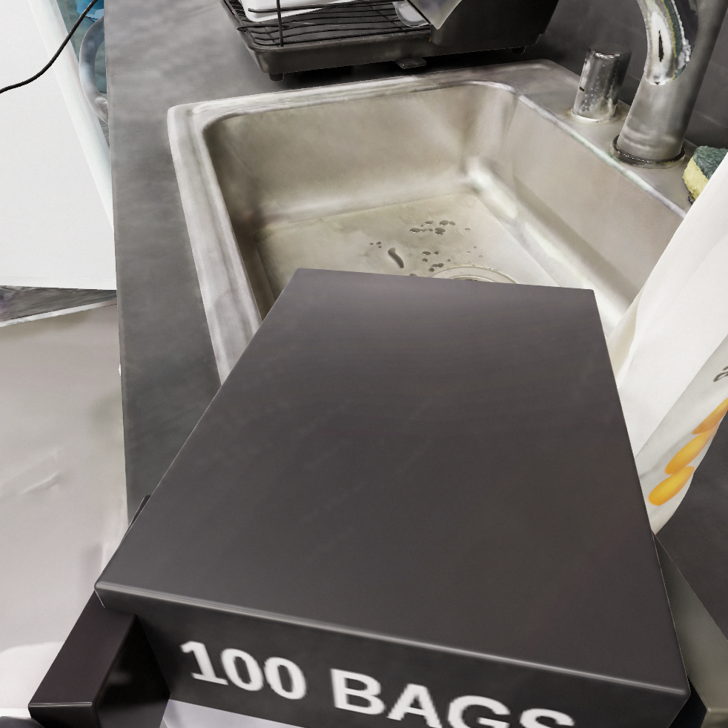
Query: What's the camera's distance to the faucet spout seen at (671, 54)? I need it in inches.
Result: 18.7
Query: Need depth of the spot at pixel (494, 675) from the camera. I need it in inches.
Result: 2.5
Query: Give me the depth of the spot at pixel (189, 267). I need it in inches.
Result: 17.1
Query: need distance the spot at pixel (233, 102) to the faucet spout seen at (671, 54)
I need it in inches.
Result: 17.3
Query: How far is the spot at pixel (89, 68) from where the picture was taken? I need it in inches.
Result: 38.2
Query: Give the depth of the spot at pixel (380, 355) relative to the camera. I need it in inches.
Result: 4.2
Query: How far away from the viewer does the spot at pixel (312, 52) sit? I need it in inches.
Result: 25.6
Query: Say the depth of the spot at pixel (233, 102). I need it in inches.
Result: 25.6
